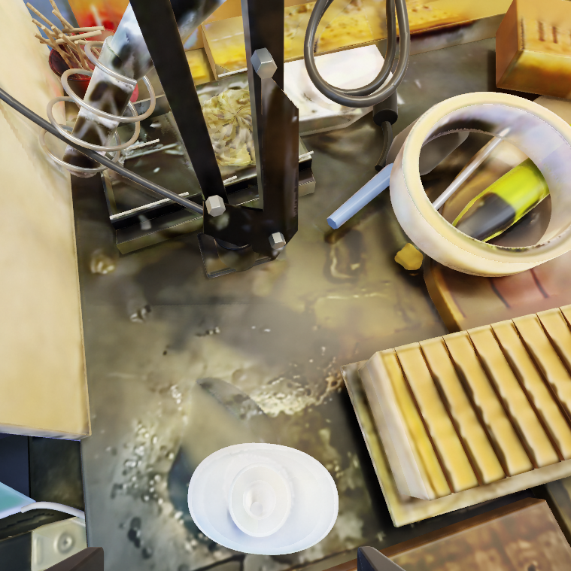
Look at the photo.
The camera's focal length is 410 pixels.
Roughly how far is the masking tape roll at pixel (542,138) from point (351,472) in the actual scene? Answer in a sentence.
The 3D distance between the masking tape roll at pixel (542,138) and point (351,472) comes to 7.6 inches.
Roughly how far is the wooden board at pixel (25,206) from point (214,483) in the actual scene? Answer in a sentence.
The 3D distance between the wooden board at pixel (25,206) and point (214,483) comes to 5.6 inches.
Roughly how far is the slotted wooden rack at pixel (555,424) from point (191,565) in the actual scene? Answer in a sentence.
The 3D distance between the slotted wooden rack at pixel (555,424) and point (191,565) comes to 5.9 inches.
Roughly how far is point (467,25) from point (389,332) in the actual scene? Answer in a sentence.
The 3D distance between point (467,25) and point (389,332) comes to 9.6 inches.
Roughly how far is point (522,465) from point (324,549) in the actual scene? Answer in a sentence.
The 3D distance between point (522,465) and point (324,549) comes to 3.4 inches.
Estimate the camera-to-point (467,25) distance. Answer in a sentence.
Looking through the camera, point (467,25) is about 11.5 inches away.
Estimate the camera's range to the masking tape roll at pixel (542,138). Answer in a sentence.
The depth of the masking tape roll at pixel (542,138) is 8.3 inches.
